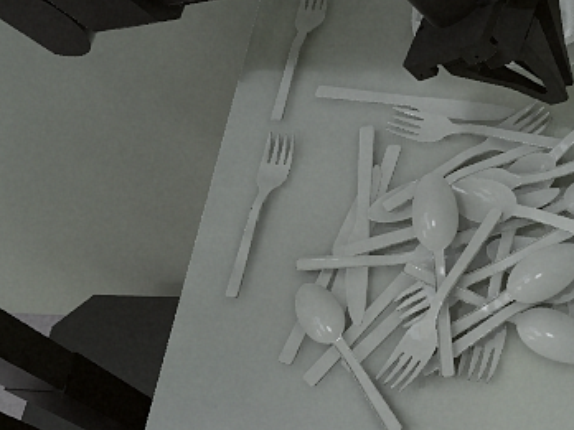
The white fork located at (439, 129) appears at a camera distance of 61.6 centimetres.
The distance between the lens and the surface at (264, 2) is 75.6 centimetres.
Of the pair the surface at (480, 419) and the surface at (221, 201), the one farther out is the surface at (221, 201).
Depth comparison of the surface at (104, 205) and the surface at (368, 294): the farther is the surface at (104, 205).
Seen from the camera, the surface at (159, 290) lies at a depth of 159.1 centimetres.
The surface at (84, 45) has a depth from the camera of 67.2 centimetres.
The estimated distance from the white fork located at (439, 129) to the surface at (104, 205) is 80.0 centimetres.
